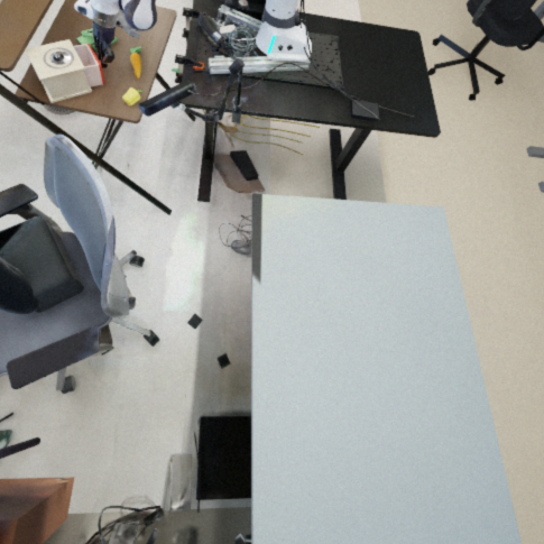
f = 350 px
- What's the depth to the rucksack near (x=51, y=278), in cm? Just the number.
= 112.8
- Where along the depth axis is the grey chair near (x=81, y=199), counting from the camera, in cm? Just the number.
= 92.8
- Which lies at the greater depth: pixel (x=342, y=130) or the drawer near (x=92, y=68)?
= pixel (x=342, y=130)
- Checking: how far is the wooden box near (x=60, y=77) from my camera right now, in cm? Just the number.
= 115.2
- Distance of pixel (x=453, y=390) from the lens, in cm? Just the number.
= 116.6
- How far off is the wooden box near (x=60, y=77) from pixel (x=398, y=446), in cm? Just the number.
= 161.0
